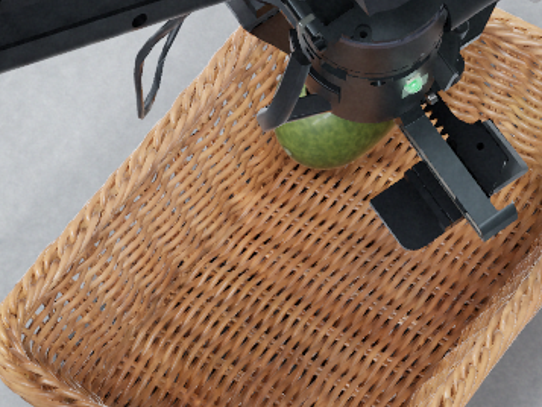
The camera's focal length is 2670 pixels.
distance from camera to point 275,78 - 1.28 m.
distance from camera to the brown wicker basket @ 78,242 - 1.20 m.
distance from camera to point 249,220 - 1.27 m.
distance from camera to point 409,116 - 1.07 m.
